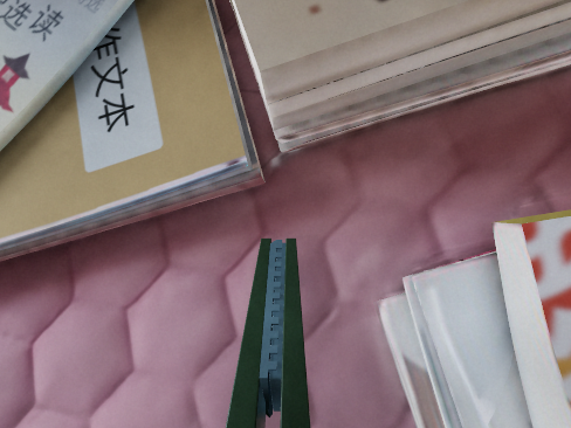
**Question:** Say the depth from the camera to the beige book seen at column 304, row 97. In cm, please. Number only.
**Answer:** 15.6

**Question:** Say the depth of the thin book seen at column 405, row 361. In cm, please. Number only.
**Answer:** 17.0

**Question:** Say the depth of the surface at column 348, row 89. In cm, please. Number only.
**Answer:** 16.1

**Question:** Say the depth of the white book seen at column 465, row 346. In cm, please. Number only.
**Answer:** 15.4

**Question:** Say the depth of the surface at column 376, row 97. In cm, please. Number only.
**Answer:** 18.3

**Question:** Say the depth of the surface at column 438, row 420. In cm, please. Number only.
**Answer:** 16.1

